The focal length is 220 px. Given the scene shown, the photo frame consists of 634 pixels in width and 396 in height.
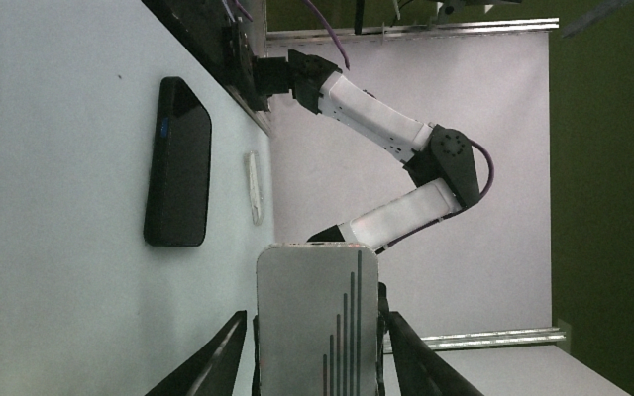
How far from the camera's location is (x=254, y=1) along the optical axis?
564mm

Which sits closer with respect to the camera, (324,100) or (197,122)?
(197,122)

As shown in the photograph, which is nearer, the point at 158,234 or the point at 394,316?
the point at 394,316

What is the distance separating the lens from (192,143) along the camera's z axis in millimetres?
218

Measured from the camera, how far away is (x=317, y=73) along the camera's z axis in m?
0.382

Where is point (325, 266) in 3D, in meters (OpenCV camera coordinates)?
(0.005, 0.039, 0.126)

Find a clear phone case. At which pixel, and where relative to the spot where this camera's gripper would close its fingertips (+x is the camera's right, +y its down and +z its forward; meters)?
[256,168], offset (-0.134, -0.149, 0.352)

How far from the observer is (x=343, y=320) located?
5.10 inches

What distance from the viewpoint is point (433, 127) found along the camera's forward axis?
0.360 m

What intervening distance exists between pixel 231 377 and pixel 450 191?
0.343m

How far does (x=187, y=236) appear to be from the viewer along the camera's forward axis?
0.203 metres

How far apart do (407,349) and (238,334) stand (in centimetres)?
9.0

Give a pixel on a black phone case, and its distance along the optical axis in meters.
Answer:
(160, 167), 0.172 meters

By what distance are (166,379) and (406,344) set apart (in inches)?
4.22

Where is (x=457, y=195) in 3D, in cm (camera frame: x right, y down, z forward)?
(20.6, -0.4, 32.5)

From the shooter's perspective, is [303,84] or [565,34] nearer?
[303,84]

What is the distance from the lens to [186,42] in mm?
253

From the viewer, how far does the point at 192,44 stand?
0.843 ft

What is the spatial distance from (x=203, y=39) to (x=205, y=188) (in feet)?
0.617
